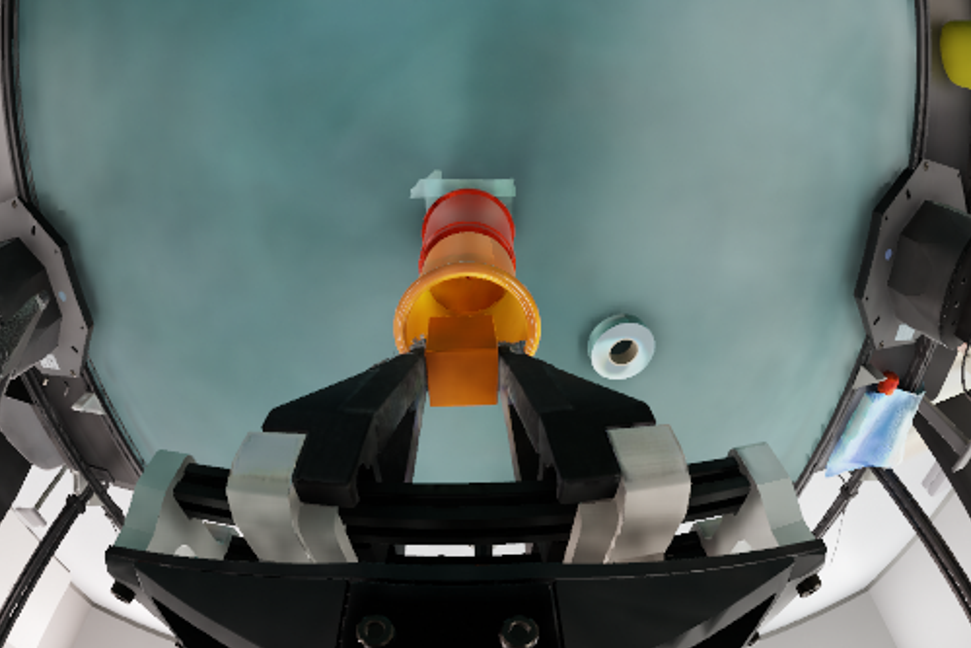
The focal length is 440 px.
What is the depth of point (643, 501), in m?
0.069
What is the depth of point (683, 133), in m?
0.262
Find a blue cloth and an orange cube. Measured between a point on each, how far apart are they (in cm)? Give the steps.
Blue cloth: pixel (890, 421), depth ≈ 37.5 cm
Orange cube: pixel (448, 362), depth ≈ 14.6 cm
Offset across the image ≈ 57.9 cm
Depth offset = 37.5 - 14.6 = 22.9 cm
Total distance = √(offset across the image² + depth offset²) = √(57.9² + 22.9²) = 62.3 cm
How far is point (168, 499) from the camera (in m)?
0.073
